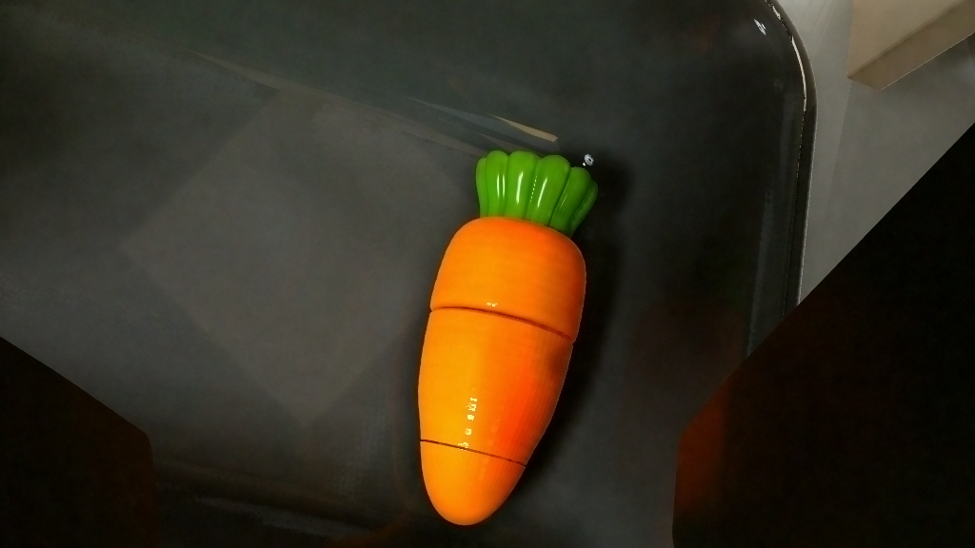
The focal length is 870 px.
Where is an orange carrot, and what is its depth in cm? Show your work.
Location: (499, 362)
Edge pixels: (435, 284), (580, 319)
Apparent size = √((580 - 435)² + (319 - 284)²) = 149 px
True size ≈ 3.6 cm
Distance from the camera = focal length · true size / apparent size = 870 · 3.6 / 149 = 21.0 cm
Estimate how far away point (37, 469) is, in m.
0.062
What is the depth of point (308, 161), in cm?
23.0
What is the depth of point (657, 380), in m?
0.205
